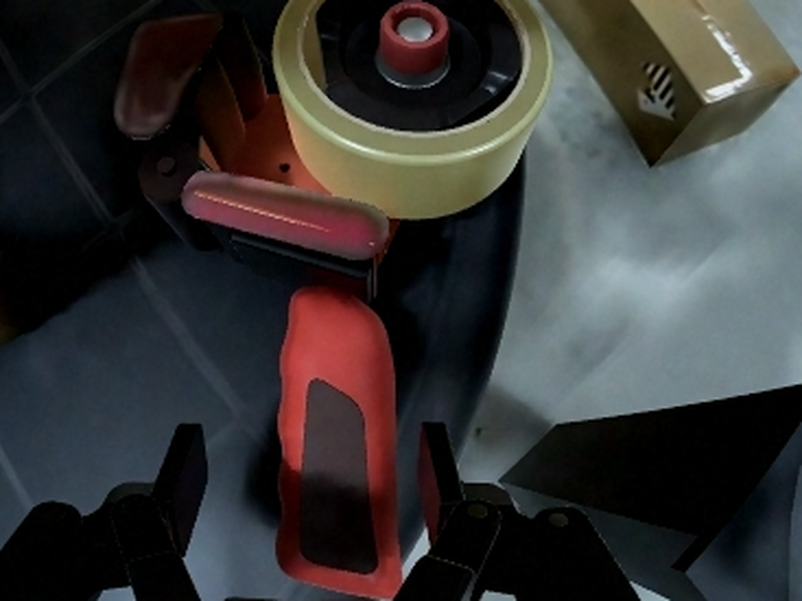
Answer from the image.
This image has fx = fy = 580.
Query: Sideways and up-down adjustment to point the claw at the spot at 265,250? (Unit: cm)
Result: left 1 cm; up 5 cm
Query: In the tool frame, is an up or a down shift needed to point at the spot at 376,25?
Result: up
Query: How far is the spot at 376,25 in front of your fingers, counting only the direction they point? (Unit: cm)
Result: 7 cm
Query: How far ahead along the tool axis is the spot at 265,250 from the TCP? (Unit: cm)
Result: 2 cm
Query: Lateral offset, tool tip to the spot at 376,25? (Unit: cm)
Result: right 2 cm
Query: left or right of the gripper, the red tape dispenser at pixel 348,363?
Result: right
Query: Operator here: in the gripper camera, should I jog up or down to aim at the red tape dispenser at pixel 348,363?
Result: up
